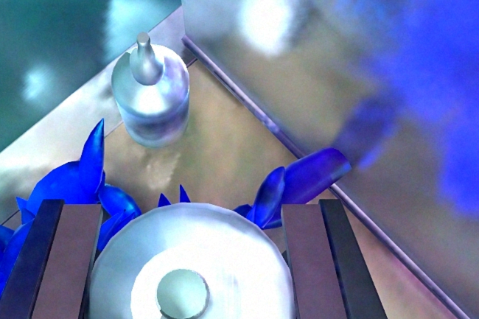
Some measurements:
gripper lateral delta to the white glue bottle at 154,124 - Left: 2 cm.
